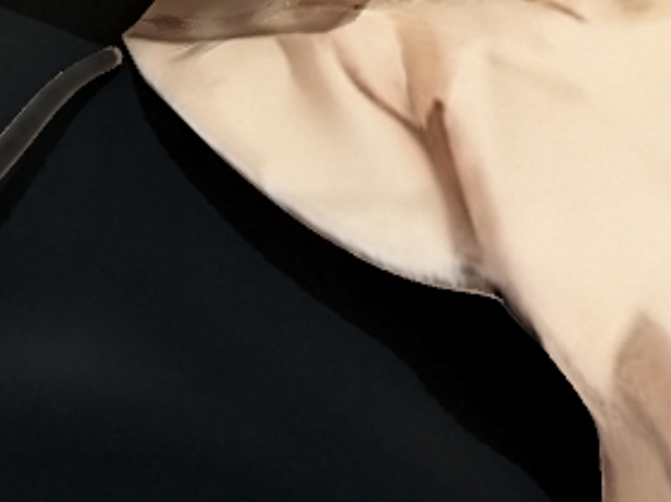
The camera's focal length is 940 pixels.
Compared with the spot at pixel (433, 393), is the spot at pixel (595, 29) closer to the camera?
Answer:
Yes.
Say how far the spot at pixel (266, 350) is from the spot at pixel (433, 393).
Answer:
The direct distance between the spot at pixel (266, 350) and the spot at pixel (433, 393) works out to 76 millimeters.
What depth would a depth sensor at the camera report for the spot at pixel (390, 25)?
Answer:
The spot at pixel (390, 25) lies at roughly 225 millimeters from the camera.
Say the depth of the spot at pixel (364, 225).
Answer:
The camera is separated from the spot at pixel (364, 225) by 231 millimeters.
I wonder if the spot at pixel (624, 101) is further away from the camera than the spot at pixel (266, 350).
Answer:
No.
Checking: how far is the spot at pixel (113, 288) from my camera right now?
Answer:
The scene depth at the spot at pixel (113, 288) is 225 millimeters.
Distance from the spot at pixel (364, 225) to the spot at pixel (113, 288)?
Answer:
Taking depth into account, the spot at pixel (113, 288) and the spot at pixel (364, 225) are 62 millimeters apart.
